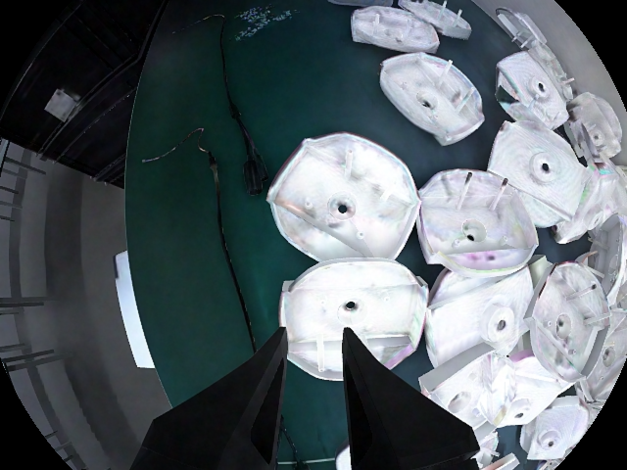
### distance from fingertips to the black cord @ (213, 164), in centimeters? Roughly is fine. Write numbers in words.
nineteen centimetres

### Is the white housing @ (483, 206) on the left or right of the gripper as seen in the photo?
right

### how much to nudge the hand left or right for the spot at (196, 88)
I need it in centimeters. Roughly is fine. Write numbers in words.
left sixteen centimetres

